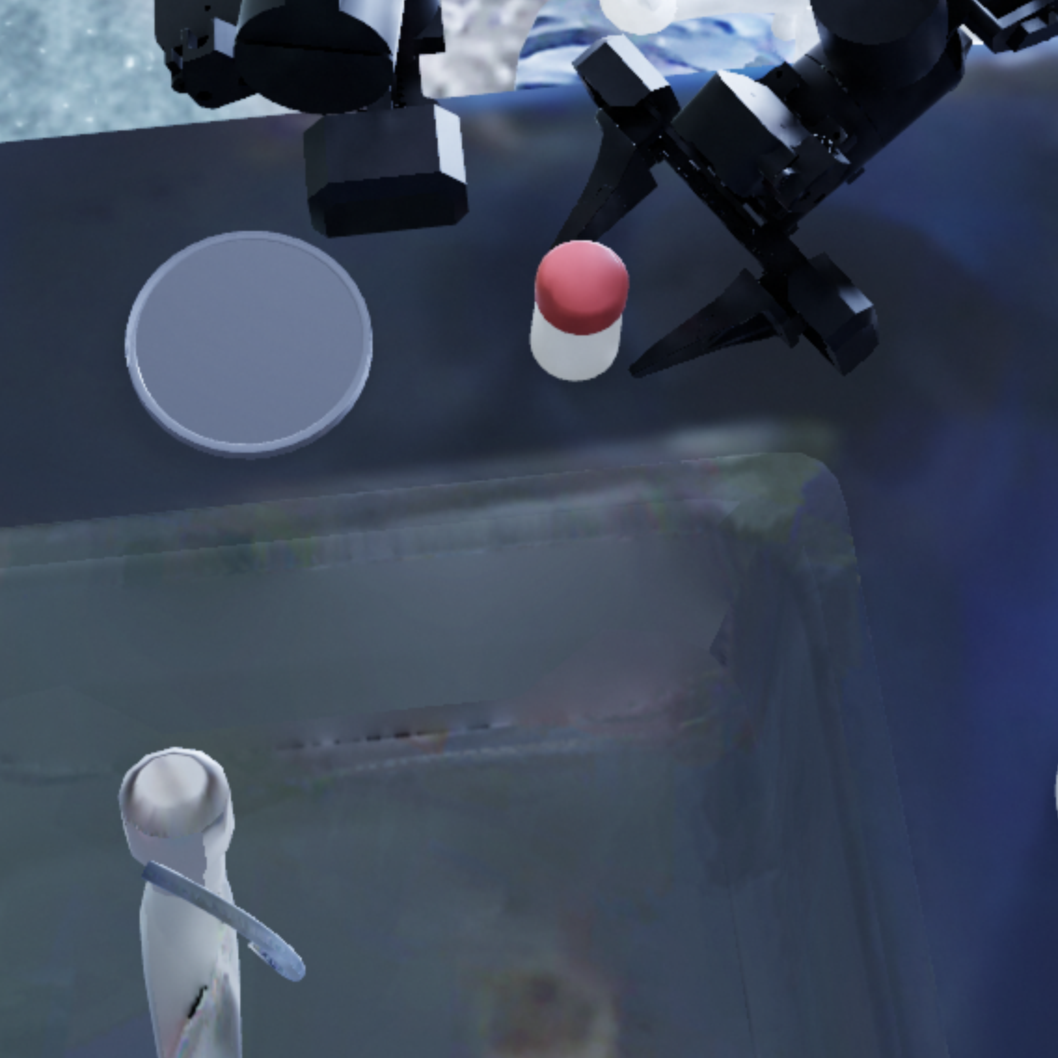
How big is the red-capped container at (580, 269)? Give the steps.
True size ≈ 4.3 cm
Opposite edges: (534, 287), (629, 287)
Size in the image = 629 - 534 = 95 px
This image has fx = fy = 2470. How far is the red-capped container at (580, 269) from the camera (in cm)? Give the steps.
Depth = focal length * true size / size in the image = 2470 * 4.3 / 95 = 111.8 cm
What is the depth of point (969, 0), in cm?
109.0
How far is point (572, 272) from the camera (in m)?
1.103
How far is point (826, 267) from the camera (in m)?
1.101
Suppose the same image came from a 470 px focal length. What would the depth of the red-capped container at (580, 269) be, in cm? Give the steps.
Depth = focal length * true size / size in the image = 470 * 4.3 / 95 = 21.3 cm
